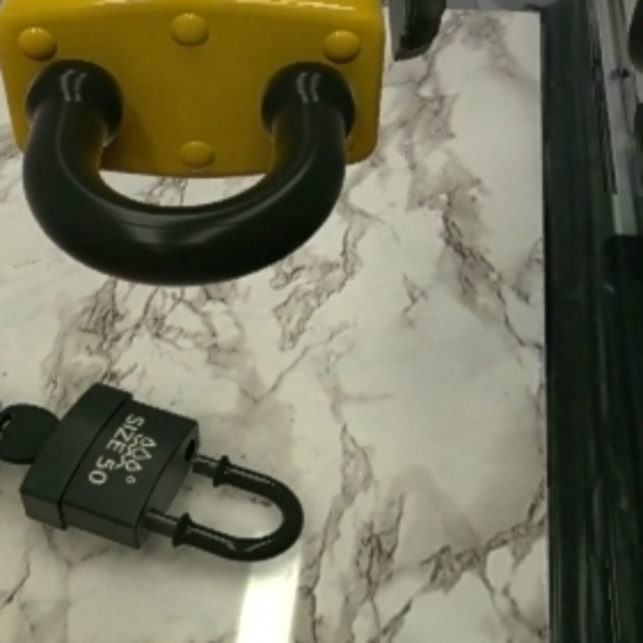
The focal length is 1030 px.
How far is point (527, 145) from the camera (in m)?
0.58
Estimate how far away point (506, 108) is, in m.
0.61
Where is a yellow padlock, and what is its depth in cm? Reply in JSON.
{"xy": [101, 24], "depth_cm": 11.2}
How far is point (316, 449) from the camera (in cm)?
42.0
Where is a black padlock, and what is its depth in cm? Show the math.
Pixel: (120, 456)
Endpoints: (43, 444), (301, 529)
Size in the image = sqrt((301 - 43)^2 + (529 - 444)^2) = 272 px
Actual size: about 10.2 cm
Distance from the camera = focal length * actual size / size in the image = 1030 * 10.2 / 272 = 38.6 cm
